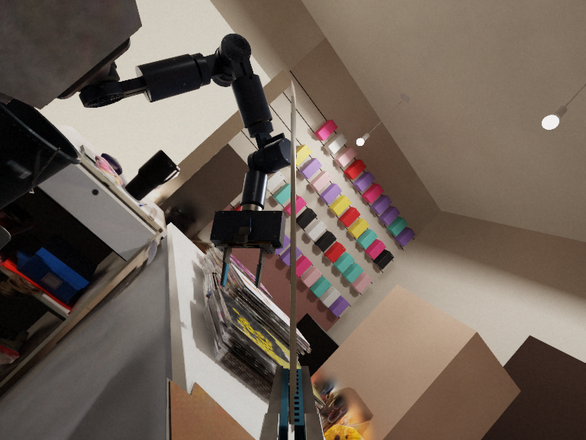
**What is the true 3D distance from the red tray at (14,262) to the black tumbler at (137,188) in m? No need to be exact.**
around 0.49 m

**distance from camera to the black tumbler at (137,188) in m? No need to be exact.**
around 1.40 m

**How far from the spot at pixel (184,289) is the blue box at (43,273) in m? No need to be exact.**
around 0.73 m

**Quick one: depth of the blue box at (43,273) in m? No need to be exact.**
around 1.27 m

